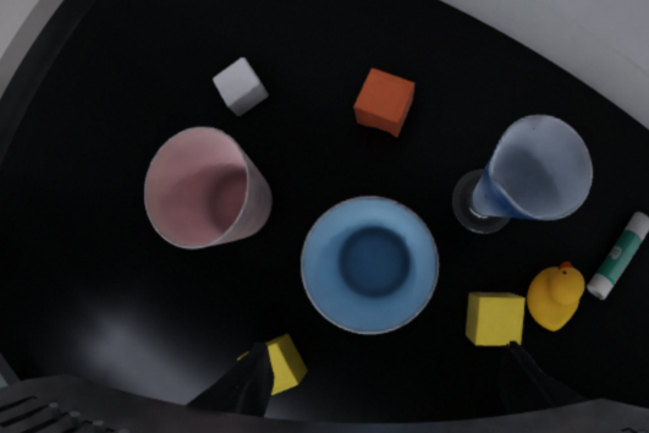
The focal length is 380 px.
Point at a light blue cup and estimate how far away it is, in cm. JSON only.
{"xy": [367, 279], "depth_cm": 28.1}
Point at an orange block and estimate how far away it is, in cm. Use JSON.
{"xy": [386, 94], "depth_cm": 26.9}
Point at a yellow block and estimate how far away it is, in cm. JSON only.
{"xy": [502, 319], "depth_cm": 24.4}
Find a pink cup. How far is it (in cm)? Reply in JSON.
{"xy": [209, 195], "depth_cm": 28.8}
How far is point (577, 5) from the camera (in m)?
0.235
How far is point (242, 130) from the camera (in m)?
0.304
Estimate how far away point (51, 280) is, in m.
0.286
